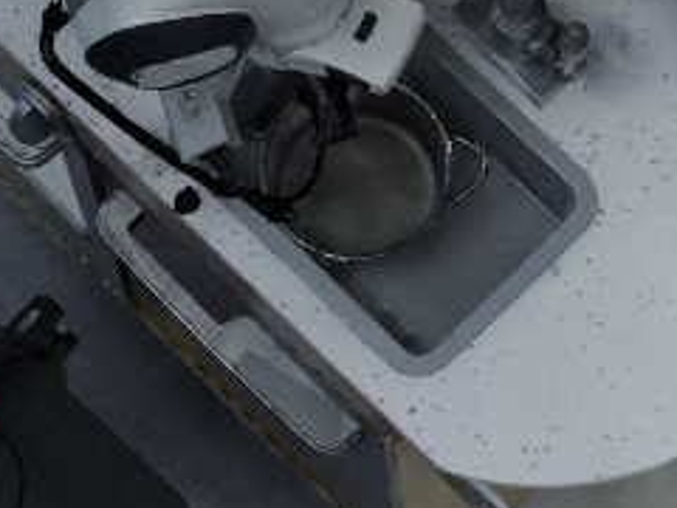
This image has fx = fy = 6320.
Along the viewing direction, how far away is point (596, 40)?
It's roughly 4.28 m from the lens.
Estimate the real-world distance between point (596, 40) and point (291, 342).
Looks like 0.29 m.
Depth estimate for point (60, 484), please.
Depth: 4.08 m.
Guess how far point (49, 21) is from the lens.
Maybe 4.08 m.
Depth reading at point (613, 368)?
Somewhere near 4.22 m.
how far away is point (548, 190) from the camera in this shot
Estimated at 4.30 m.
